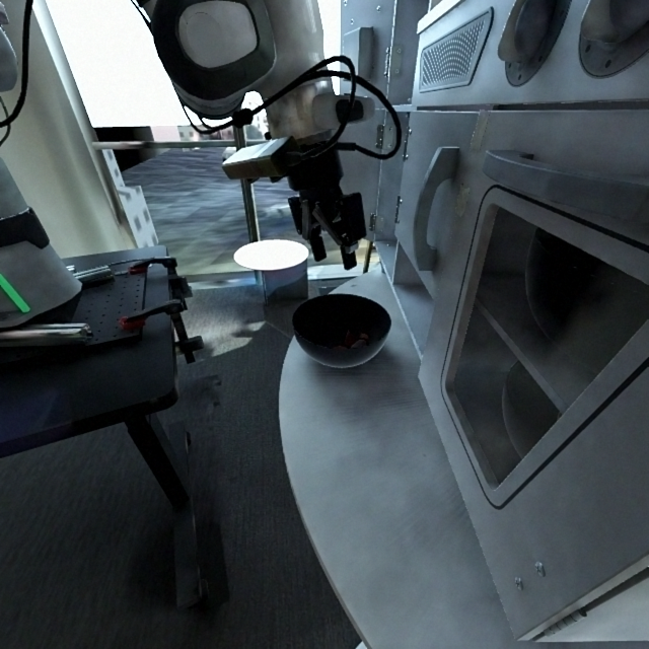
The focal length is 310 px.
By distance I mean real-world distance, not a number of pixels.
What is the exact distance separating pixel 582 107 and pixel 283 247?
1817 mm

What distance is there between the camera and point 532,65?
0.186 m

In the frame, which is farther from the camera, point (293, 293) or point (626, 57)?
point (293, 293)

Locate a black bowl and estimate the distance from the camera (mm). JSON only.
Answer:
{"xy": [328, 331], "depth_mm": 598}

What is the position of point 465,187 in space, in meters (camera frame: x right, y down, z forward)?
(0.125, -0.121, 0.270)

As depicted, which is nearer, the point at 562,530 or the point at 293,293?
the point at 562,530

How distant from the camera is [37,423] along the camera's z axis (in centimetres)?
37.8

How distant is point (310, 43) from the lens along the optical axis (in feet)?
1.039

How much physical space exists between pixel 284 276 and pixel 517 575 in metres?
1.926

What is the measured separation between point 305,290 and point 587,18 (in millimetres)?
2002

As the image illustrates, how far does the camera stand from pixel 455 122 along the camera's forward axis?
0.293m

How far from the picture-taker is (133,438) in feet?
2.423

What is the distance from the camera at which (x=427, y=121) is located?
37.1 cm

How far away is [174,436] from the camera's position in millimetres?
1142

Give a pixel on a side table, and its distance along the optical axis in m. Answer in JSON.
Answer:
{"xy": [281, 272], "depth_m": 2.004}

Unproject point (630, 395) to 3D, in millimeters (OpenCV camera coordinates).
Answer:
(127, 30, 127)

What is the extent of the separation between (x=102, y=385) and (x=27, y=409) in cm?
8.3

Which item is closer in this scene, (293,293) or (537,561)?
(537,561)

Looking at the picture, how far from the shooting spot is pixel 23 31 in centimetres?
31.9
